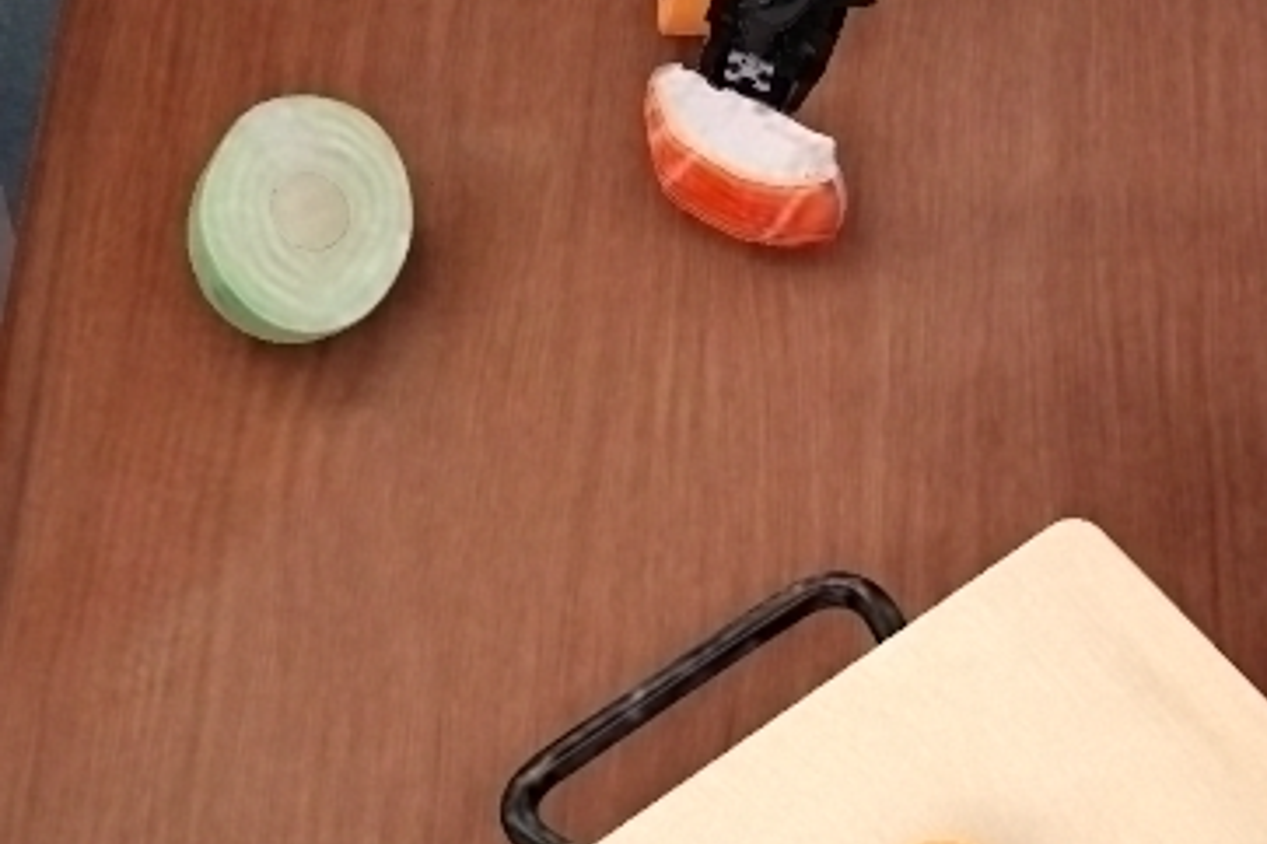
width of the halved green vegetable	2 in
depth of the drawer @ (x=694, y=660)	33 in
